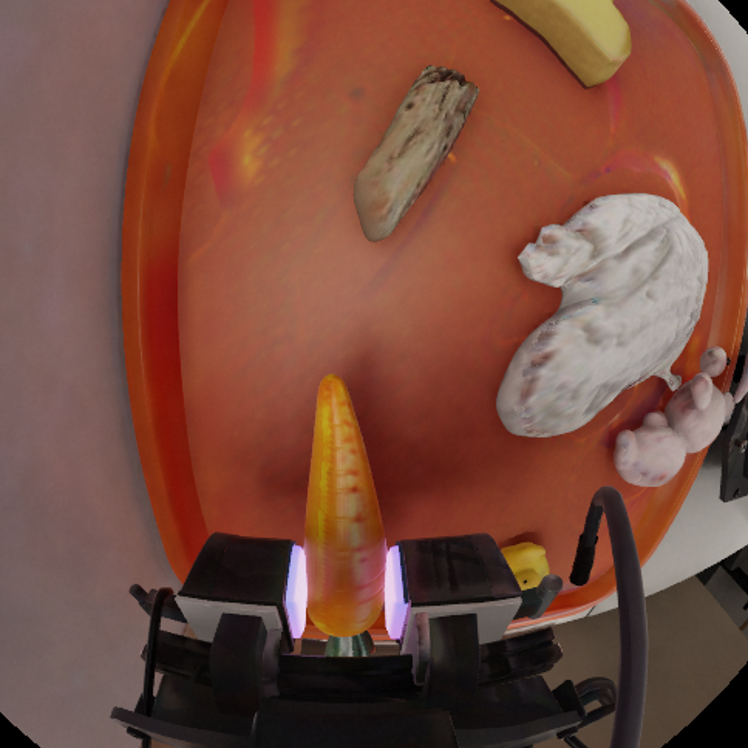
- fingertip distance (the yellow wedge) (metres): 0.205
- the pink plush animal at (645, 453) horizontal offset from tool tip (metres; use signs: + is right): +0.133
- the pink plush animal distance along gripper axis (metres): 0.016
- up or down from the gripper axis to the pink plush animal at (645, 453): up
